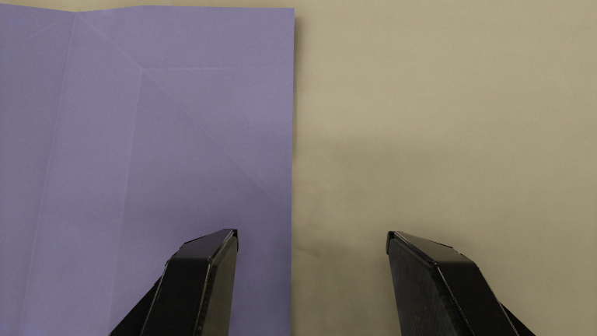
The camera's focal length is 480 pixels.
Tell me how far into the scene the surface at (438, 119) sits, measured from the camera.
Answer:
Approximately 6.0 inches.
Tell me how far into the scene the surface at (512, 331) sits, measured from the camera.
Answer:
Approximately 2.6 inches.
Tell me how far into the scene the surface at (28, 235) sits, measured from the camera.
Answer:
Approximately 5.3 inches.
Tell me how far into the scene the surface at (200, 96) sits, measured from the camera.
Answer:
Approximately 5.9 inches.
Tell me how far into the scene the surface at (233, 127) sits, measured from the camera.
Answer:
Approximately 5.8 inches.
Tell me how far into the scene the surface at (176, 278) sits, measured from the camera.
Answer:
Approximately 3.0 inches.
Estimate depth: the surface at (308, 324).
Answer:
Approximately 5.2 inches.
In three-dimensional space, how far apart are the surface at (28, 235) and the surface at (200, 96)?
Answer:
Approximately 2.5 inches.
